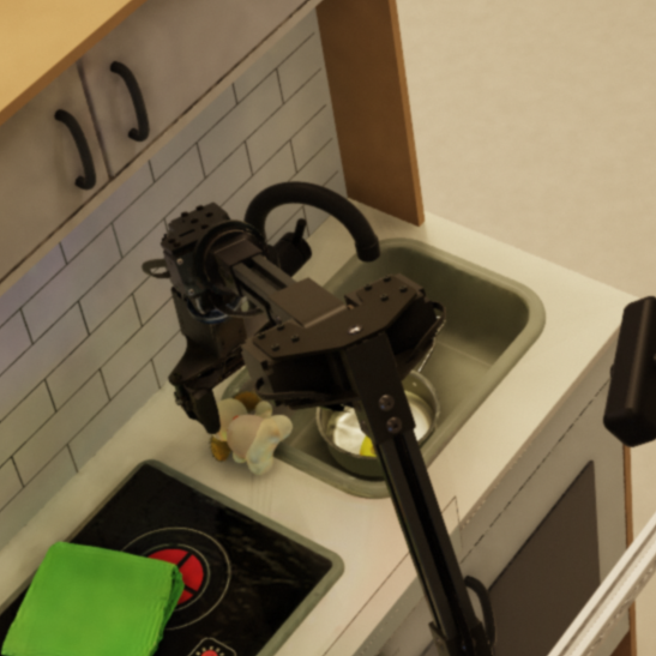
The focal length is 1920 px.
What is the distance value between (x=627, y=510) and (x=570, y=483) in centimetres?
15.6

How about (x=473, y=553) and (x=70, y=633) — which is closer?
(x=70, y=633)

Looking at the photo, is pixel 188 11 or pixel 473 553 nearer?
pixel 188 11

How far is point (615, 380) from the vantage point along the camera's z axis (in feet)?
3.470

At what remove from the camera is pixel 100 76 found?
3.969 feet

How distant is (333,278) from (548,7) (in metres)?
1.423

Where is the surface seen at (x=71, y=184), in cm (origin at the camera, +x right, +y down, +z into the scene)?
(-16.5, -9.2, 122.7)

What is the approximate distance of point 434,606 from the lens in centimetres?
108.5

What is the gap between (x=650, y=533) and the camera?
1378 millimetres

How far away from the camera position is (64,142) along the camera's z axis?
47.46 inches

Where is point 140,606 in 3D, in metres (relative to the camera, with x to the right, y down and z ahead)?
(-0.133, 0.198, 1.368)

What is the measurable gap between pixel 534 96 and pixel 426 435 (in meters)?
1.337

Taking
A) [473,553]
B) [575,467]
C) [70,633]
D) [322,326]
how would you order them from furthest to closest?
[575,467]
[473,553]
[70,633]
[322,326]

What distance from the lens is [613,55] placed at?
279.3 centimetres

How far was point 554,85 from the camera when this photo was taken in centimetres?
276.4

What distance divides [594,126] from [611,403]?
1.690 metres

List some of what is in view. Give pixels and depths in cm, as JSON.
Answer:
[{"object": "green folded cloth", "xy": [84, 631], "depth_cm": 135.9}]

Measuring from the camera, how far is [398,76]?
1496 mm
